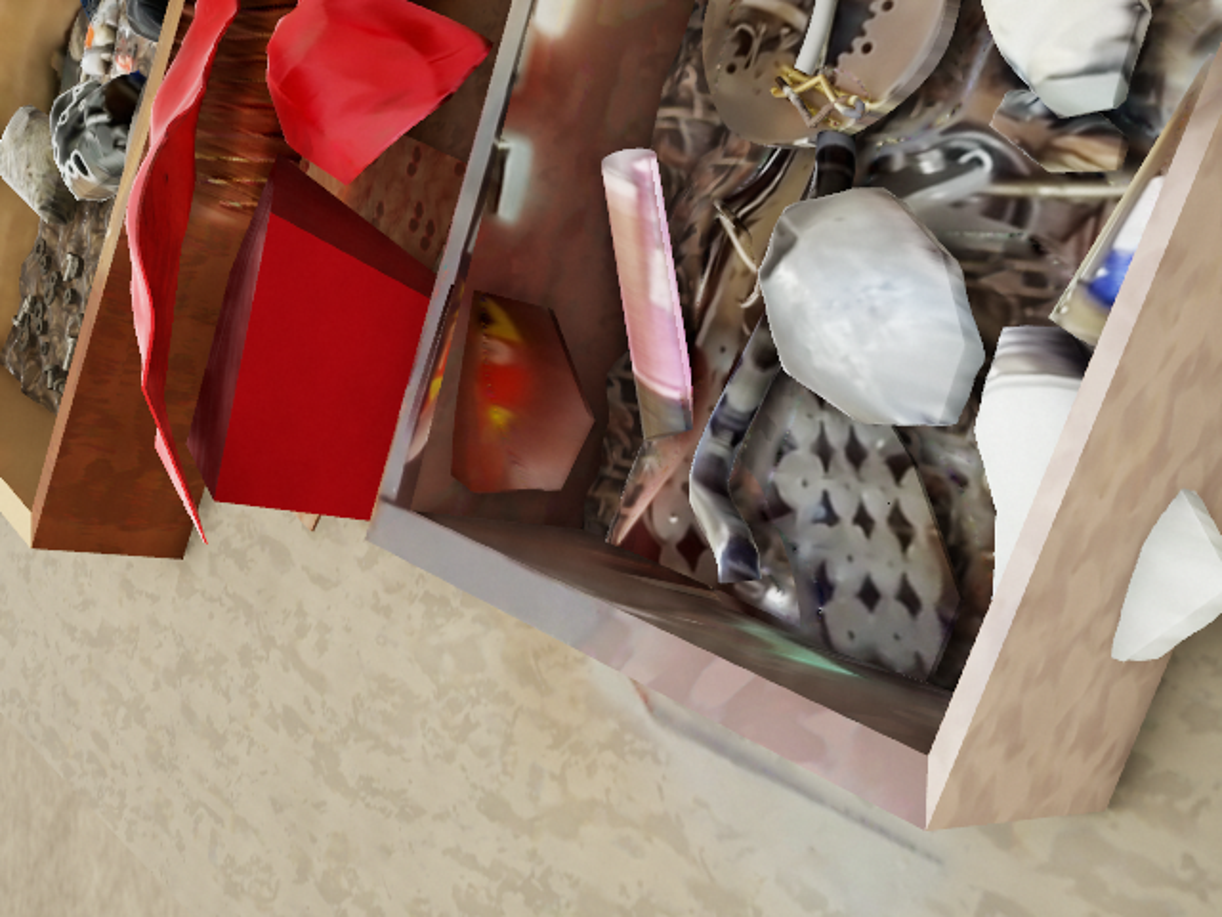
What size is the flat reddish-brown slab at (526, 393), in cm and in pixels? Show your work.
Physical size: about 7.7 cm
Opposite edges: (513, 492), (539, 305)
Size in pixels = sqrt((539 - 513)^2 + (492 - 305)^2) = 189 px
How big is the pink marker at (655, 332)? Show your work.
Physical size: about 12.0 cm
Opposite edges: (627, 149), (671, 435)
Size in pixels = sqrt((671 - 627)^2 + (435 - 149)^2) = 289 px
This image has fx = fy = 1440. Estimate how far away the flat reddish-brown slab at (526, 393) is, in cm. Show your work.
Distance from the camera = focal length * physical size / size in pixels = 1440 * 7.7 / 189 = 58.7 cm
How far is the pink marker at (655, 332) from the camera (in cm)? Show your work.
Distance from the camera = focal length * physical size / size in pixels = 1440 * 12.0 / 289 = 59.8 cm
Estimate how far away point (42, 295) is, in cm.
111.8
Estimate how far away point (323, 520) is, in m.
0.826
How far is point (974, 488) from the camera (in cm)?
50.0
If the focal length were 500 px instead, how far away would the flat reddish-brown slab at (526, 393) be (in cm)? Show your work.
Distance from the camera = focal length * physical size / size in pixels = 500 * 7.7 / 189 = 20.4 cm
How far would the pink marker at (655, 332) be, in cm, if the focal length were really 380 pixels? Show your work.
Distance from the camera = focal length * physical size / size in pixels = 380 * 12.0 / 289 = 15.8 cm
